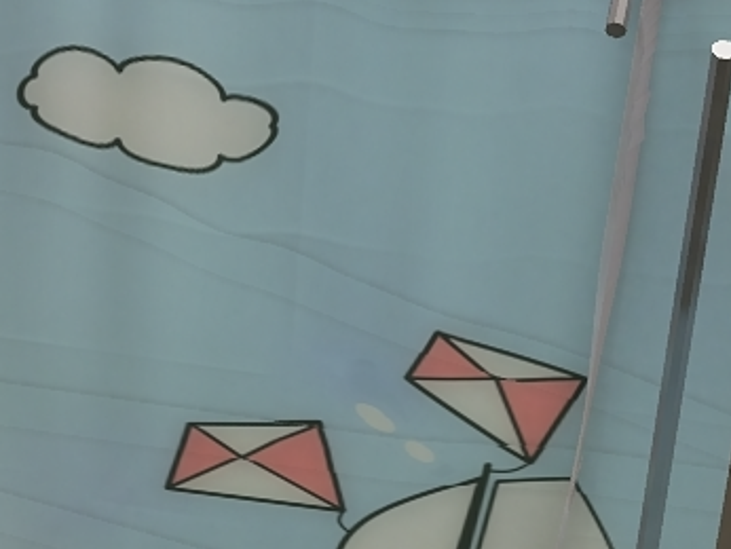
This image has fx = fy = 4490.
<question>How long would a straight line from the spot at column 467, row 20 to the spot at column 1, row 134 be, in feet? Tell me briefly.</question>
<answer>I'd say 1.5 ft.</answer>
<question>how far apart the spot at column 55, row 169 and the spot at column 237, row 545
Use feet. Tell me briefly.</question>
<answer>It comes to 1.7 ft.</answer>
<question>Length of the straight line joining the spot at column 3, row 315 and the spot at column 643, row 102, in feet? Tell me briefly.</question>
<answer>I get 2.2 ft.</answer>
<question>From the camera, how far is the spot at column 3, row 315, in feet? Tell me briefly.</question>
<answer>Its depth is about 13.5 ft.</answer>
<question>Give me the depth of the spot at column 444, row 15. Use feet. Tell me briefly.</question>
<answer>The depth is 12.4 ft.</answer>
